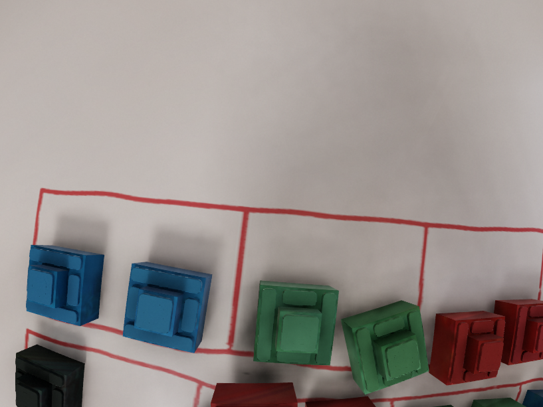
what is distance of the spot at (x=399, y=405) to the camera
No need to be exact. Say it as you would aloud.
fourteen centimetres
I need to know: is the blue block at (x=179, y=322) over 9.3 centimetres from the camera? (Y/N)
Y
What's the camera depth reading for the green block at (x=371, y=338)? No need to be exact. Say it as you would aloud.
thirteen centimetres
